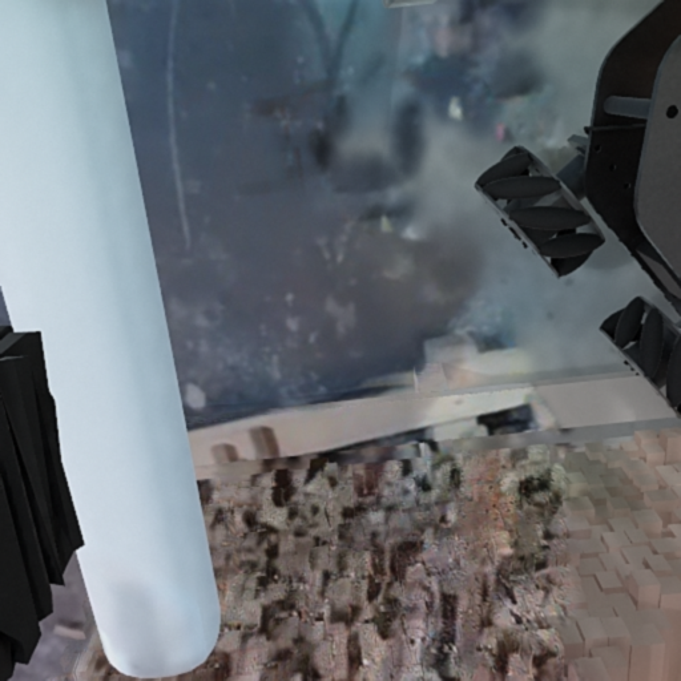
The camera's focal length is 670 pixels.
From the viewpoint of this photo, point (194, 431) is 100.7 centimetres away.
Of the wooden pallet at pixel (281, 428) and point (123, 164), the more remote from the camera is the wooden pallet at pixel (281, 428).
A straight line from the wooden pallet at pixel (281, 428) to point (123, 164) would be 88.8 centimetres long.
Point (287, 419) is at a depth of 100.1 centimetres.
Between point (109, 482) and point (555, 412), the more distant from the lens is point (555, 412).
Point (555, 412) lies at a distance from point (194, 431) of about 54.3 centimetres.
Judging by eye, point (361, 536) is 87.5 centimetres from the camera.
